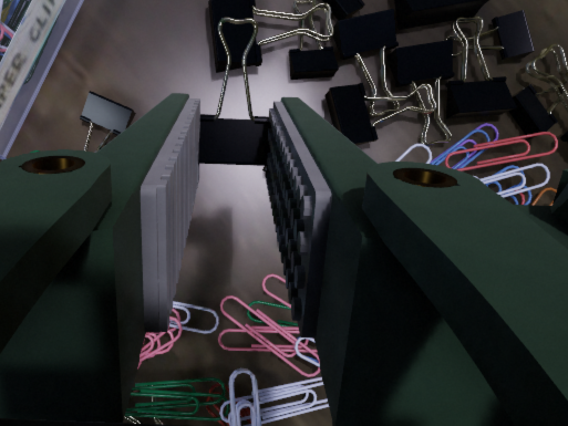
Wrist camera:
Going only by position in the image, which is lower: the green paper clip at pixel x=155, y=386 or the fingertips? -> the green paper clip at pixel x=155, y=386
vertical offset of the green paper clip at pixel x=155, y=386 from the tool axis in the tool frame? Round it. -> down: 0.10 m
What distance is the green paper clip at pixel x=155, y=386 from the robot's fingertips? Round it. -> 0.11 m
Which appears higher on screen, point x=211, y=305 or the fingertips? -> the fingertips
